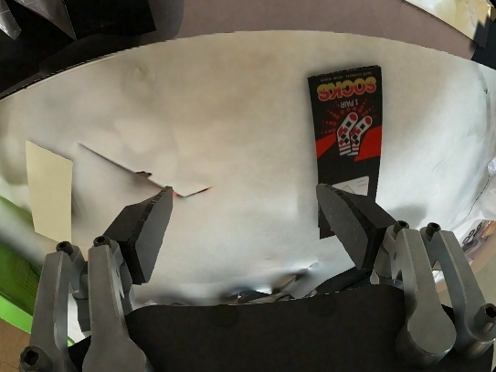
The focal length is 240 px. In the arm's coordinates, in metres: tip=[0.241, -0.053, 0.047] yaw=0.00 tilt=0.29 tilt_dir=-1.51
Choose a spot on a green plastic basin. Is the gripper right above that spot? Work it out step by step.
Green plastic basin: at (5, 273)
Where the gripper would land: (236, 130)
Error right in the picture: about -0.390 m
Error up in the picture: about -0.183 m
Picture right, in the arm's axes = (cos(yaw), sin(yaw)) = (cos(0.00), sin(0.00)) = (1.000, 0.000)
Picture up, in the arm's axes = (-sin(yaw), cos(yaw)) = (0.000, 1.000)
Move = error right * picture right + error up * picture up = -0.390 * (1.000, 0.000) + (-0.183) * (0.000, 1.000) = (-0.390, -0.183) m
Target = tip + move = (0.241, -0.053) + (-0.390, -0.183) = (-0.149, -0.236) m
Distance to move = sqrt((-0.390)^2 + (-0.183)^2) = 0.431 m
Lined up (within 0.02 m)? 0.431 >= 0.02, so no
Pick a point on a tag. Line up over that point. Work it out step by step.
Tag: at (53, 170)
Where the gripper would land: (236, 130)
Error right in the picture: about -0.193 m
Error up in the picture: about -0.025 m
Picture right, in the arm's axes = (cos(yaw), sin(yaw)) = (cos(0.00), sin(0.00)) = (1.000, 0.000)
Picture up, in the arm's axes = (-sin(yaw), cos(yaw)) = (0.000, 1.000)
Move = error right * picture right + error up * picture up = -0.193 * (1.000, 0.000) + (-0.025) * (0.000, 1.000) = (-0.193, -0.025) m
Target = tip + move = (0.241, -0.053) + (-0.193, -0.025) = (0.048, -0.078) m
Distance to move = sqrt((-0.193)^2 + (-0.025)^2) = 0.195 m
Lined up already (within 0.02 m)? 0.195 >= 0.02, so no
